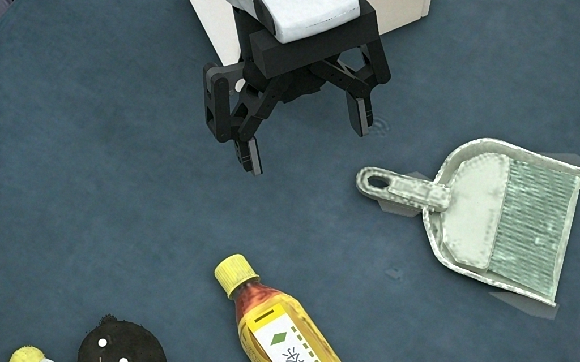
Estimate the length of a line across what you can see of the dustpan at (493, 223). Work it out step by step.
Actual size: about 17.6 cm
Edges: (378, 202), (568, 237)
Size in the image = sqrt((568 - 378)^2 + (237 - 202)^2) = 193 px
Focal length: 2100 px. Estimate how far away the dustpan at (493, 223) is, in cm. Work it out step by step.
Depth = focal length * actual size / size in the image = 2100 * 17.6 / 193 = 191.5 cm
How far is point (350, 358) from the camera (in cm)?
185.1
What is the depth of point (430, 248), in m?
1.90
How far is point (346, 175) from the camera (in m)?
1.93
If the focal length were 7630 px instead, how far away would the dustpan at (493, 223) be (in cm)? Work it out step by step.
Depth = focal length * actual size / size in the image = 7630 * 17.6 / 193 = 695.8 cm
